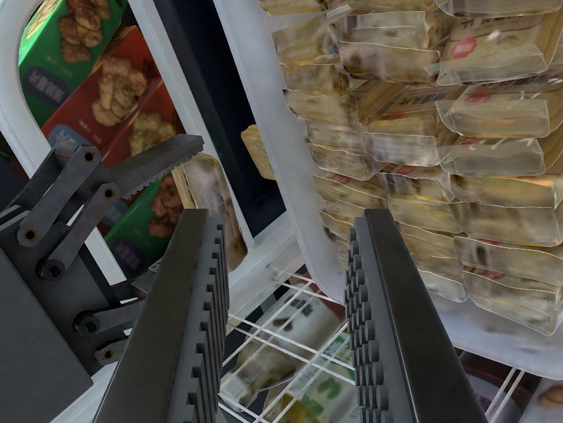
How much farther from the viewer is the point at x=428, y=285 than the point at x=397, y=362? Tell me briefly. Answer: Roughly 29.4 centimetres.
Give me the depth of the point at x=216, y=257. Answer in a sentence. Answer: It's roughly 9.3 centimetres from the lens.
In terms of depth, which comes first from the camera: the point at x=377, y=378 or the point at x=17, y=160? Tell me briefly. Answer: The point at x=377, y=378, by the look of it.
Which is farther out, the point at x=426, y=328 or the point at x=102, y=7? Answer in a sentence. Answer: The point at x=102, y=7 lies farther out.
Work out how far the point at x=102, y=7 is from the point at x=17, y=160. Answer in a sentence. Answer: I get 16.8 centimetres.
